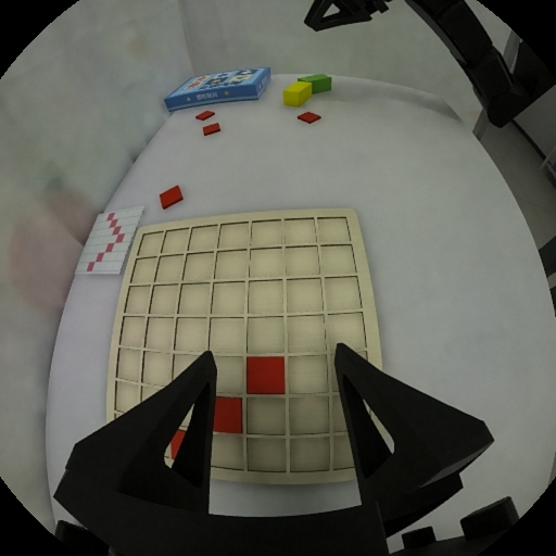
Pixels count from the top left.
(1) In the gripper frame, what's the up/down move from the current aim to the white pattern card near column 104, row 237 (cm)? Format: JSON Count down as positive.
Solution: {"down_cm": -2.3}
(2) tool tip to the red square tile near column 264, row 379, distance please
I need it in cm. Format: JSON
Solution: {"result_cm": 5.3}
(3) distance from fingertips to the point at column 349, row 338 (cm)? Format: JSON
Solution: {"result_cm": 7.5}
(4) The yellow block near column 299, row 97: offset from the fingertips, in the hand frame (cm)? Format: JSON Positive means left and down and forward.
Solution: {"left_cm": -4.9, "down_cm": -20.6, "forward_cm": 31.3}
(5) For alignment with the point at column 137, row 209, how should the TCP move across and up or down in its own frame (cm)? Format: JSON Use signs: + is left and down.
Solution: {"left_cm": 16.0, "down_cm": -4.8}
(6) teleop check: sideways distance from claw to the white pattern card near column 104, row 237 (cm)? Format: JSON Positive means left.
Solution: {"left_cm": 20.2}
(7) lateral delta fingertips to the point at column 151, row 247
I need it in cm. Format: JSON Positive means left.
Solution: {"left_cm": 11.9}
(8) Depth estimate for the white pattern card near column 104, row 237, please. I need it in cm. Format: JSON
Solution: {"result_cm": 23.0}
